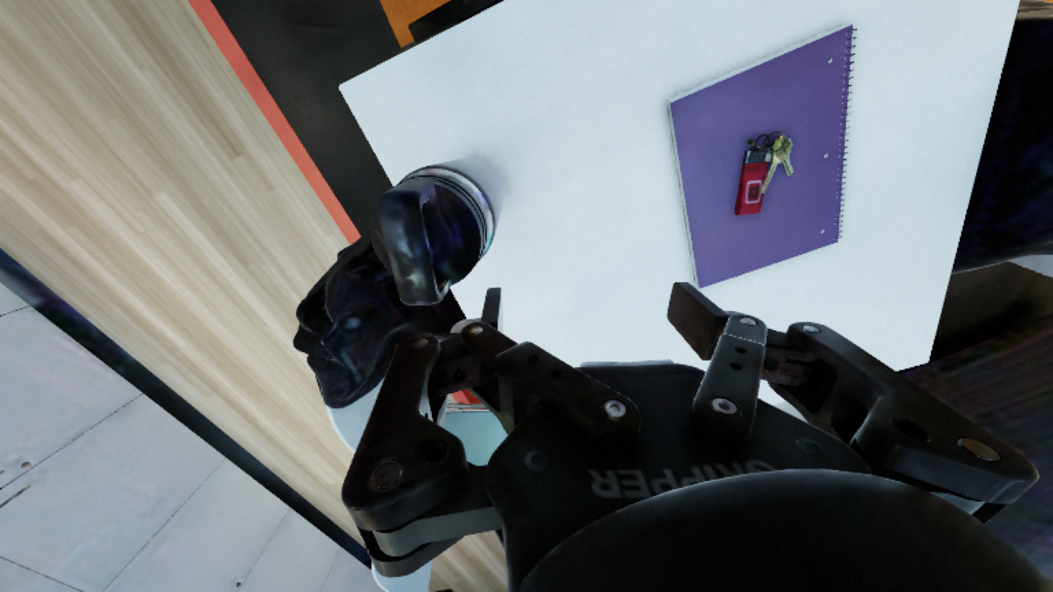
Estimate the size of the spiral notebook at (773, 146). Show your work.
Real span ≈ 27.0 cm
Edge pixels: (759, 57), (791, 257)
Apparent span = √((791 − 759)² + (257 − 57)²) = 203 px
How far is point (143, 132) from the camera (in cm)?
101.1
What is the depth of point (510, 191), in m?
0.422
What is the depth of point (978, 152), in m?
0.412
